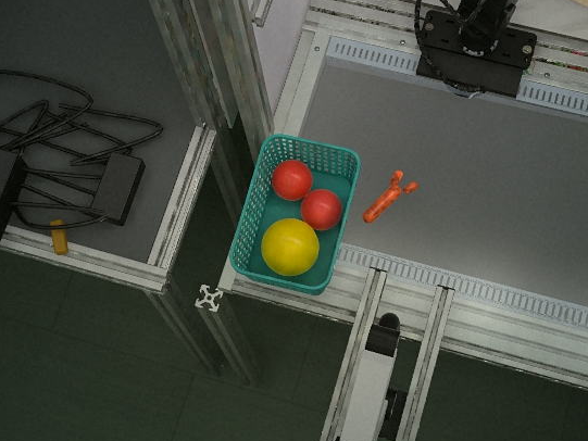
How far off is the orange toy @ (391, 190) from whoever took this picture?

193 centimeters.

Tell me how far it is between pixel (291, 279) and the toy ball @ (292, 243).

10 centimeters.

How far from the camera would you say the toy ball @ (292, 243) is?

183 centimeters.

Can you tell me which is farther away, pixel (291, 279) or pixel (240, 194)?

Pixel (240, 194).

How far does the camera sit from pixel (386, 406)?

170 centimeters.

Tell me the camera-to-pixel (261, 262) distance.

192 centimeters.

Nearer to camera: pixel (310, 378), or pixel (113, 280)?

Pixel (113, 280).

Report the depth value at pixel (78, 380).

266 centimeters.

